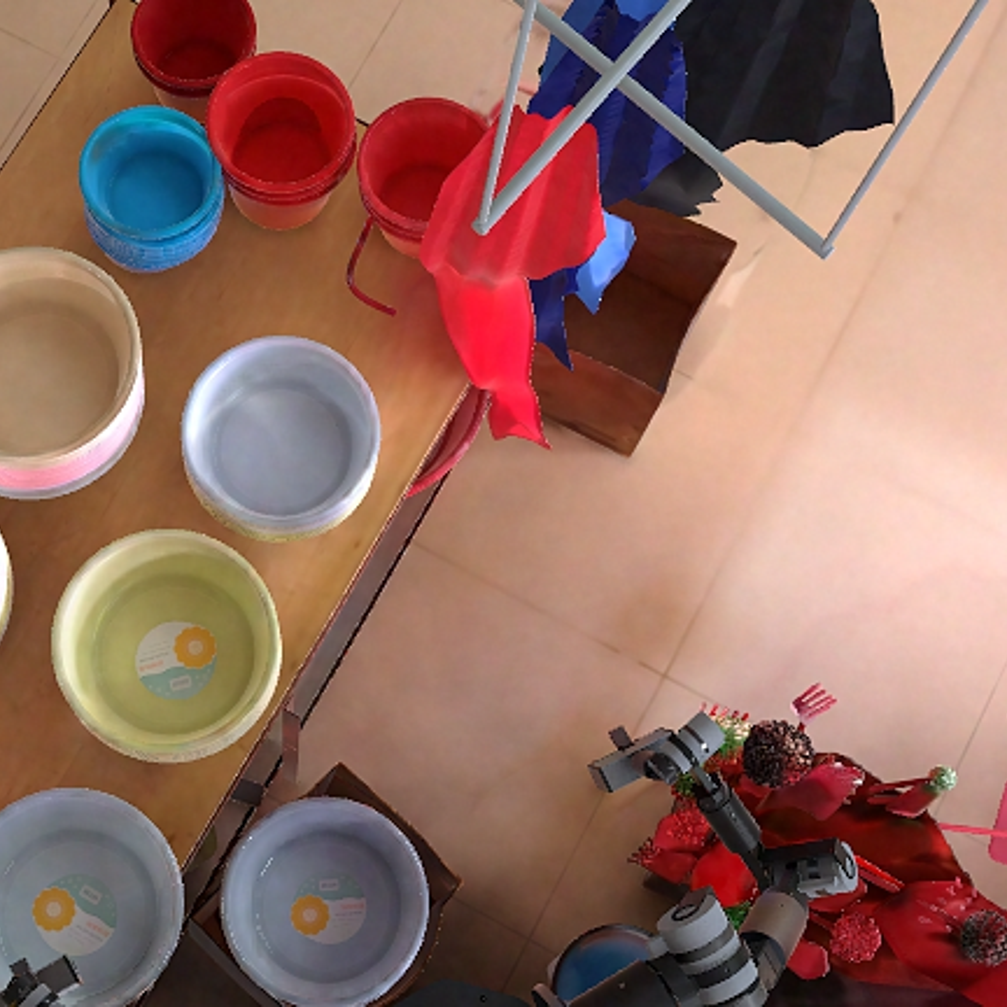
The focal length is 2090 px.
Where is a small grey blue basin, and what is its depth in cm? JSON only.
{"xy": [285, 453], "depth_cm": 354.2}
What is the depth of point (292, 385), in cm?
356.8
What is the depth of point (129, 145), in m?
3.605
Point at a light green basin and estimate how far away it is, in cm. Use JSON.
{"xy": [166, 658], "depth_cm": 344.9}
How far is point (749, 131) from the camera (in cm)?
327.8
